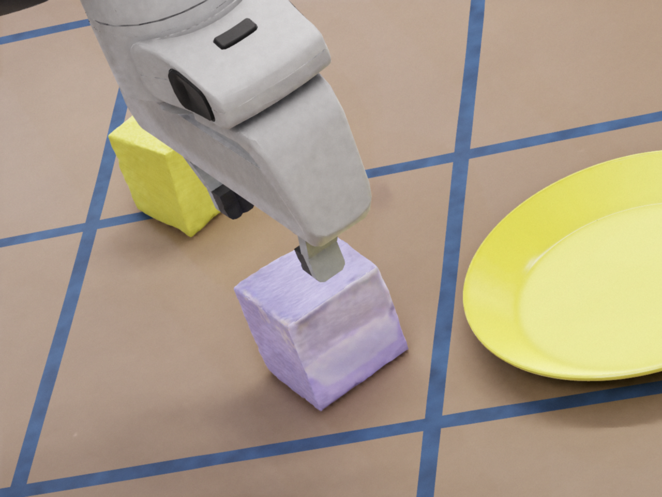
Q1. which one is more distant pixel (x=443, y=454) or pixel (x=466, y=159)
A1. pixel (x=466, y=159)

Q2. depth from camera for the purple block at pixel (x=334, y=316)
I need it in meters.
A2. 1.38

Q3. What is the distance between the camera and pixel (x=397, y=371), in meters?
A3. 1.41

